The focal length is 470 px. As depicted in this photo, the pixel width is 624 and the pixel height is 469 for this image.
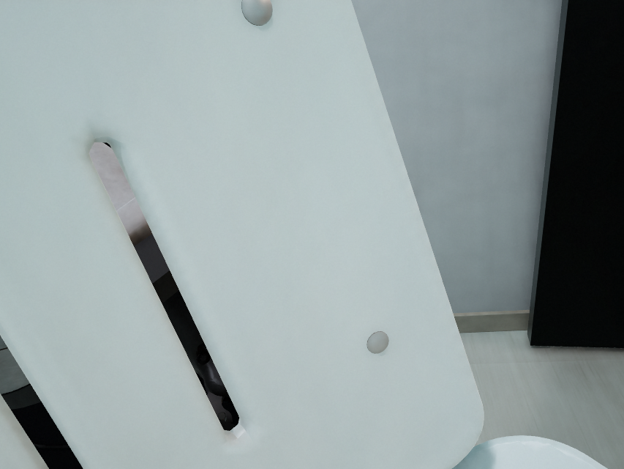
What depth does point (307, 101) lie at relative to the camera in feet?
0.588

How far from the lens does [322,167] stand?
18.7cm

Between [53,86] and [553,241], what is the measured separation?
867mm

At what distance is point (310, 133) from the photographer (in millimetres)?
183

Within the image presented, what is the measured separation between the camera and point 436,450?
0.805 feet

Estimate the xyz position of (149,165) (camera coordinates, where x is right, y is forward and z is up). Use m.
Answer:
(-0.055, 0.161, 0.023)

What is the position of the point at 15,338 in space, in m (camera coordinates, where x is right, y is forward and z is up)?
(-0.092, 0.149, -0.032)

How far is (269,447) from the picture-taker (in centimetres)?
20.7

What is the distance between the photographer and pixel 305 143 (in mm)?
183

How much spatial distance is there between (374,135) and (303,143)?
31 millimetres

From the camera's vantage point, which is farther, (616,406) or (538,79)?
(616,406)

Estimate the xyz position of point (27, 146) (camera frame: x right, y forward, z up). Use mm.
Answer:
(-85, 143, 26)

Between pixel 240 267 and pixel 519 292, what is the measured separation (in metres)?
0.931

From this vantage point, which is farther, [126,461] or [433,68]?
[433,68]

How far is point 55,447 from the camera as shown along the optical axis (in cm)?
70.1

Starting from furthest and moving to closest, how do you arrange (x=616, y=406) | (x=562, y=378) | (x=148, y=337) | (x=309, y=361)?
(x=562, y=378), (x=616, y=406), (x=309, y=361), (x=148, y=337)

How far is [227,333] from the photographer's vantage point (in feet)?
0.614

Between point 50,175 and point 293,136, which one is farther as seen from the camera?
point 293,136

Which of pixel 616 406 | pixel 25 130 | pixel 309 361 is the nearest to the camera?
pixel 25 130

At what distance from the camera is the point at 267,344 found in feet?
0.643

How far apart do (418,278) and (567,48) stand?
0.643 metres

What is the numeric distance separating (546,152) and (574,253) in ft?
0.633
